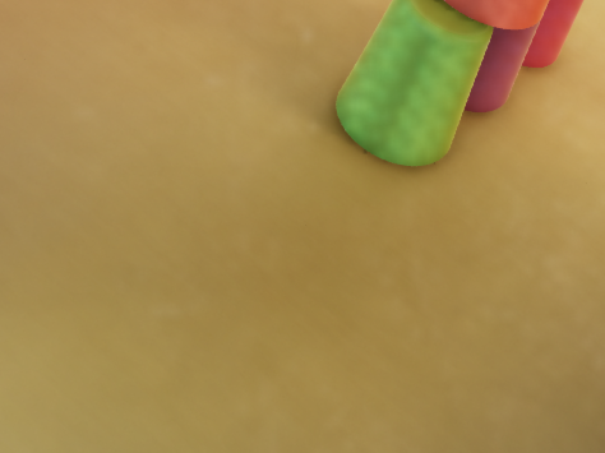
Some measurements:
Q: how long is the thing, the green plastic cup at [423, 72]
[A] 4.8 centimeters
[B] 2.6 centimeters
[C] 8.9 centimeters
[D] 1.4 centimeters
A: C
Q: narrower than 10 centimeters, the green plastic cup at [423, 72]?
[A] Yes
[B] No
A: A
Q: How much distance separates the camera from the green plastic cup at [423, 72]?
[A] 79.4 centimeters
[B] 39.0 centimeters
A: B
